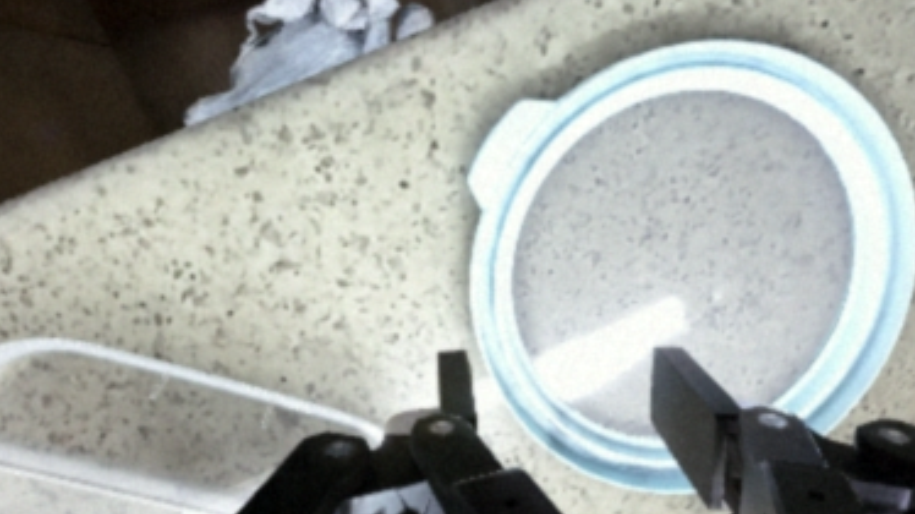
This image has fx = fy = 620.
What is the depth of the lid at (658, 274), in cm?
25.6
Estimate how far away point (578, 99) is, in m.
0.241
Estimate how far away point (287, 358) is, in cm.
25.5
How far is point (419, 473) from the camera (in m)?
0.111
